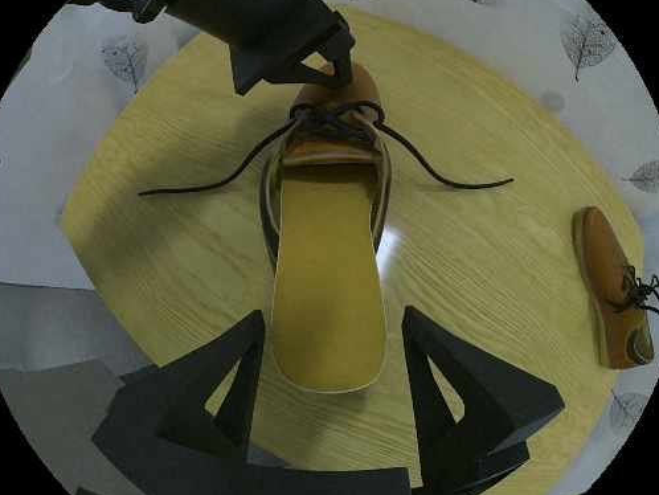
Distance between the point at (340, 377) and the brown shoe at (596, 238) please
342 mm.

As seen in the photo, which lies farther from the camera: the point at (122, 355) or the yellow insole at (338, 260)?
The point at (122, 355).

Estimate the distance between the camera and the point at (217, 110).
252 mm.

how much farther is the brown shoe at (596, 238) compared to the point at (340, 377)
87 mm.

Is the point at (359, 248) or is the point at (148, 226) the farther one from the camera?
The point at (148, 226).

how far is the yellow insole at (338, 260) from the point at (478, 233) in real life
174 mm.

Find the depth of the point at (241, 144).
241 mm.

